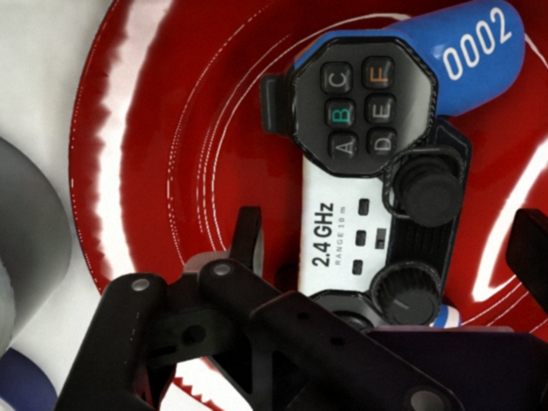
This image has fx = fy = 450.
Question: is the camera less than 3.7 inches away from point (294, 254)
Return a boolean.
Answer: false

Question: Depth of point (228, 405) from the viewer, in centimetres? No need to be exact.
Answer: 22 centimetres

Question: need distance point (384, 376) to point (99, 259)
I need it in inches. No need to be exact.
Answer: 6 inches

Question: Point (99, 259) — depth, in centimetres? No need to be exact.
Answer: 19 centimetres

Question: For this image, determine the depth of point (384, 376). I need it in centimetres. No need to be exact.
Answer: 7 centimetres

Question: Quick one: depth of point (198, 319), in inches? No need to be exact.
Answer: 4 inches

